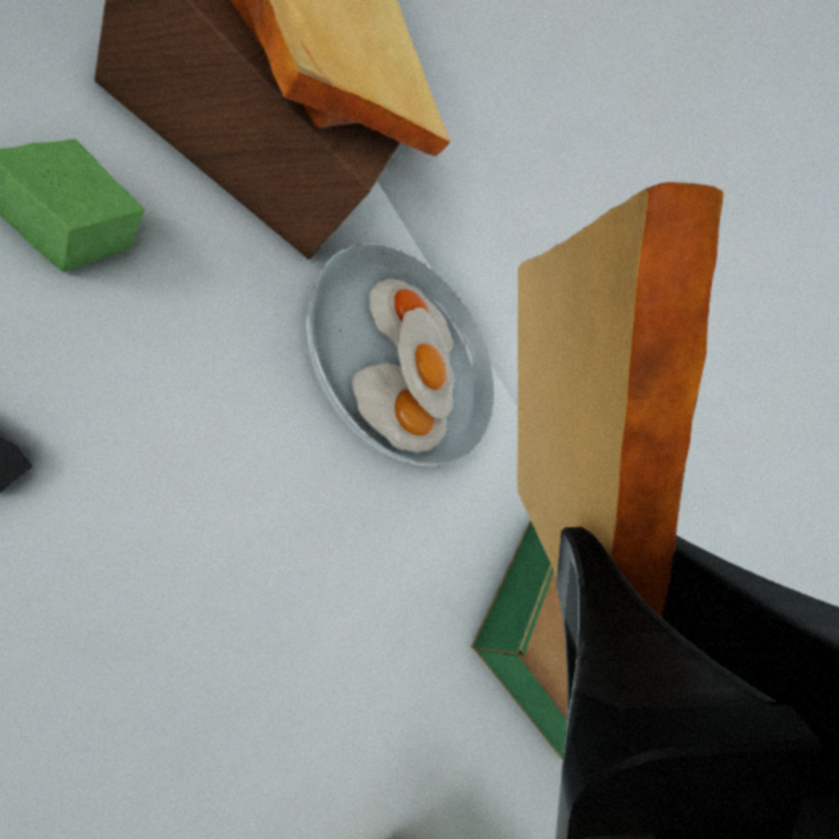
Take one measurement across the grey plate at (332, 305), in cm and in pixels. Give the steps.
Physical span ≈ 18.0 cm
Edge pixels: (344, 247), (452, 462)
Span in pixels = sqrt((452 - 344)^2 + (462 - 247)^2) = 241 px
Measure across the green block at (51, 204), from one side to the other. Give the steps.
Physical span ≈ 4.7 cm
Edge pixels: (21, 235), (96, 160)
Span in pixels = sqrt((96 - 21)^2 + (235 - 160)^2) = 106 px
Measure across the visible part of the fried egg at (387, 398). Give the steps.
Physical span ≈ 8.0 cm
Edge pixels: (361, 369), (430, 448)
Span in pixels = sqrt((430 - 361)^2 + (448 - 369)^2) = 105 px
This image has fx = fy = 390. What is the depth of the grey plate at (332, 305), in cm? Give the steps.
Depth = focal length * physical span / span in pixels = 390 * 18.0 / 241 = 29.1 cm
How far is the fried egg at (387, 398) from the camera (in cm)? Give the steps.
Depth = focal length * physical span / span in pixels = 390 * 8.0 / 105 = 29.7 cm
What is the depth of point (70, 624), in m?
0.156
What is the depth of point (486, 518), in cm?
35.2
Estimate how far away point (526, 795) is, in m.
0.304
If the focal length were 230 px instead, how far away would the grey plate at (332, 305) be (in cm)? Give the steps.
Depth = focal length * physical span / span in pixels = 230 * 18.0 / 241 = 17.2 cm
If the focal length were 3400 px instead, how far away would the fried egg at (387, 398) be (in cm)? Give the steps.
Depth = focal length * physical span / span in pixels = 3400 * 8.0 / 105 = 259.0 cm
